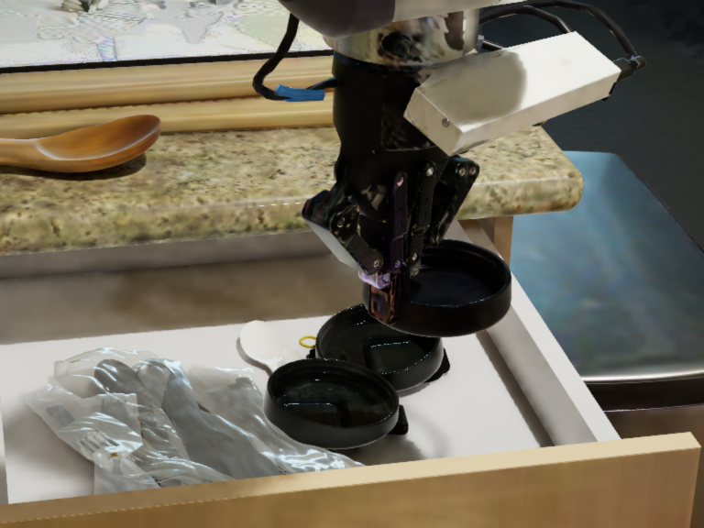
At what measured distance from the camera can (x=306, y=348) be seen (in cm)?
131.4

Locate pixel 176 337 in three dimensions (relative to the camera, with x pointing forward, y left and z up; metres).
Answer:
(1.324, 0.136, -0.057)

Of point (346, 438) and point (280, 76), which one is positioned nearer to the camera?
point (346, 438)

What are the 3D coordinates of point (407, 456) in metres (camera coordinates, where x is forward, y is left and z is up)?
(1.186, -0.038, -0.133)

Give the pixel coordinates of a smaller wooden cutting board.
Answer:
(95, 90)

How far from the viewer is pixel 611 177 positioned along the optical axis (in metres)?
1.804

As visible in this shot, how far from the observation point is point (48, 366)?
1.281m

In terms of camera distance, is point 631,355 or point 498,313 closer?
point 498,313

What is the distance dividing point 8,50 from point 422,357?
0.434 meters

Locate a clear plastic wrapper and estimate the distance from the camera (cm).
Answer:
[103,434], 115.9 cm

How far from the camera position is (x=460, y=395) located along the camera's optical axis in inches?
49.55

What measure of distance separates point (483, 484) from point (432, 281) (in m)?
0.148

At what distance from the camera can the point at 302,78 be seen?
1.393 metres

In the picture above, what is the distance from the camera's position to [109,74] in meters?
1.384

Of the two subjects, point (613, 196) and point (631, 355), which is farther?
point (613, 196)

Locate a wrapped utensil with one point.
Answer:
[121,375]

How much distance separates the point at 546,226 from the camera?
169.0 cm

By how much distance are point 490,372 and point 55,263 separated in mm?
377

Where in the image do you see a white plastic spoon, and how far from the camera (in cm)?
(257, 335), 132.1 cm

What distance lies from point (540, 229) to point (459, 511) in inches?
27.00

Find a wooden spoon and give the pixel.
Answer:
(141,131)

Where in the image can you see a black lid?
[311, 408]

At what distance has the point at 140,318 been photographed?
1350 millimetres
